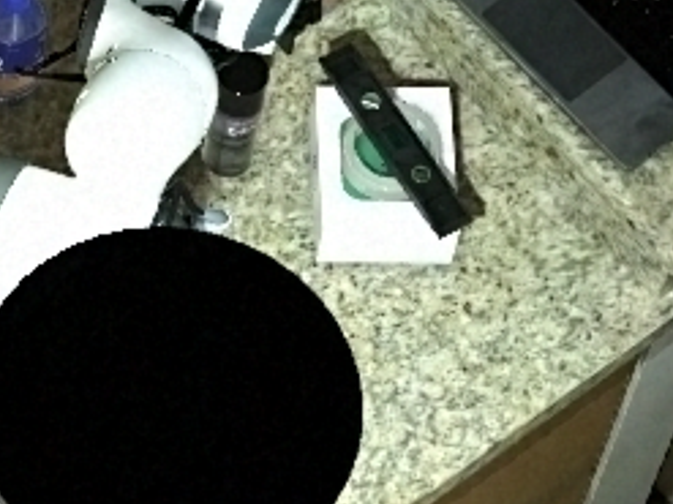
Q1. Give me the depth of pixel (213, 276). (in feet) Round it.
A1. The depth is 9 ft.

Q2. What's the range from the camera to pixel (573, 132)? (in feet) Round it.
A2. Around 15 ft.

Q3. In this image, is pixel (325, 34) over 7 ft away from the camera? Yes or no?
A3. yes

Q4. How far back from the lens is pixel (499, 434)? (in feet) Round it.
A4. Looks like 15 ft.

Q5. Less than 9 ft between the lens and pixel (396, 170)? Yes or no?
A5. no

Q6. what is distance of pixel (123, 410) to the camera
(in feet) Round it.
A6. Its depth is about 9 ft.

